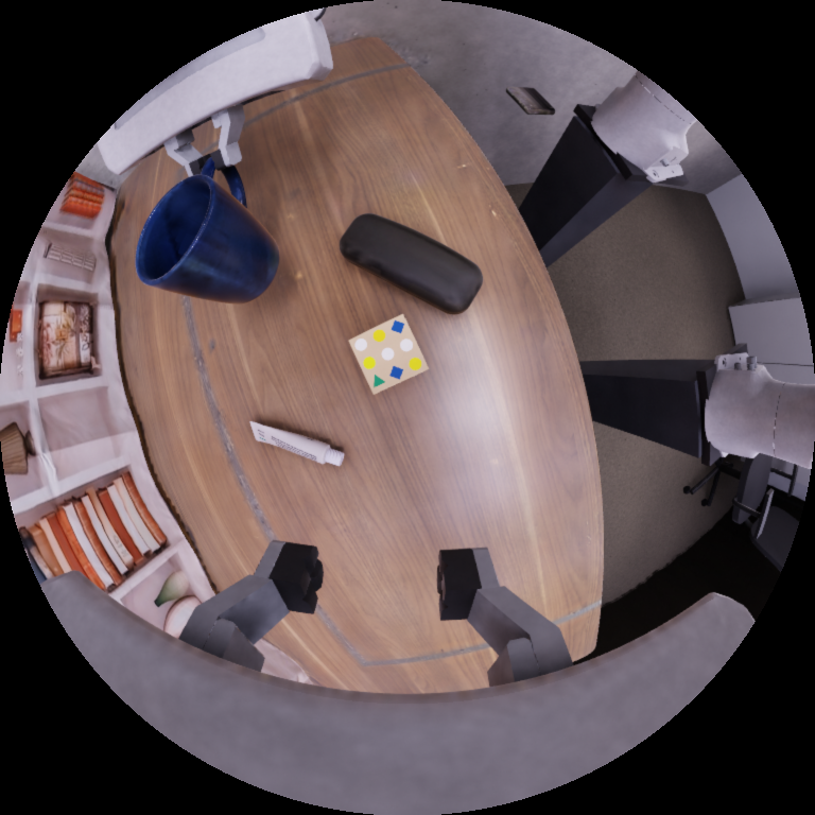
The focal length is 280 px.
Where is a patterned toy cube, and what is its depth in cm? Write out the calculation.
Pixel: (399, 354)
Edge pixels: (375, 326), (401, 381)
Size in the image = √((401 - 375)² + (381 - 326)²) = 61 px
Actual size ≈ 5.6 cm
Depth = focal length · actual size / size in the image = 280 · 5.6 / 61 = 25.7 cm
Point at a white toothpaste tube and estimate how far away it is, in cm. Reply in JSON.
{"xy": [265, 434], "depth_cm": 30.9}
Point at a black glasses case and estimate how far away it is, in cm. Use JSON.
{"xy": [371, 243], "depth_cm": 25.4}
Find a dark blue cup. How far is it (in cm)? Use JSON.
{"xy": [196, 225], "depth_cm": 14.8}
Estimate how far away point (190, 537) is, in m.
0.366
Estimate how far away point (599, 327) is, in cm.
108.9
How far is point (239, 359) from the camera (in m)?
0.317
